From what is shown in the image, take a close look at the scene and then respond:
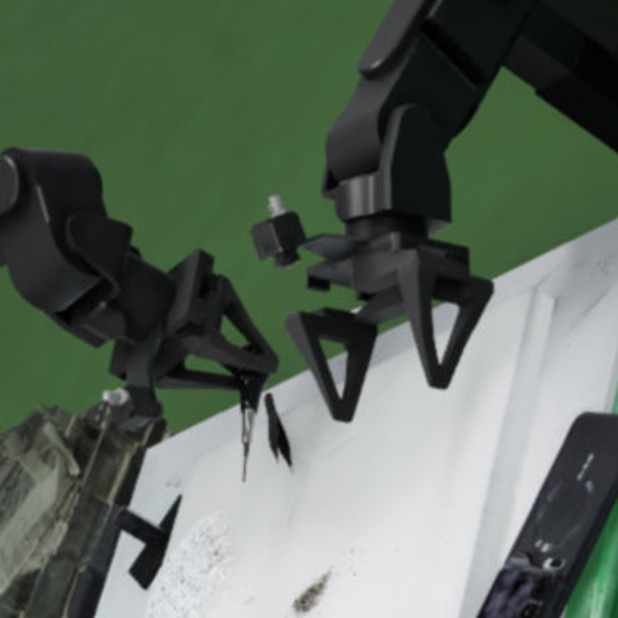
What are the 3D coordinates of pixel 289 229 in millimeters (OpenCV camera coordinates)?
(-13, -51, 2139)

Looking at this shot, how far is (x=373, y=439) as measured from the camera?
235.1cm

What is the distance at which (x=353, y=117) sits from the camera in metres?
2.22

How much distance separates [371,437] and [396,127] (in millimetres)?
272

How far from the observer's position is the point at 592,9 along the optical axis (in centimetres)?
262.9

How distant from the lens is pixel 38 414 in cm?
264.8

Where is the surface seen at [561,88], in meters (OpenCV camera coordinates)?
(0.209, -0.183, 2.726)

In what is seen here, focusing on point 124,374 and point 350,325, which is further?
point 124,374

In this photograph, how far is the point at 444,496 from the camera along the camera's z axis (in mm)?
2227

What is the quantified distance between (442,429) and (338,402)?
101 millimetres

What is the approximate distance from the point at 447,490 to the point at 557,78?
1.947 ft

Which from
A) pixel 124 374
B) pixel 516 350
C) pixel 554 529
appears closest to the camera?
pixel 554 529

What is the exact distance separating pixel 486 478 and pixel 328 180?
0.752 feet

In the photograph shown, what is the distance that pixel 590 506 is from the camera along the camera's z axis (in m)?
2.10

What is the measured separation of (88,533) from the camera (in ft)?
8.72

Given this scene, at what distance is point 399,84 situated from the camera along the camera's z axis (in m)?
2.21

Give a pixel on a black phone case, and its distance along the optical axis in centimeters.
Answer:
(590, 478), 211.4 centimeters

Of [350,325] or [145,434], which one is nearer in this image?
[350,325]
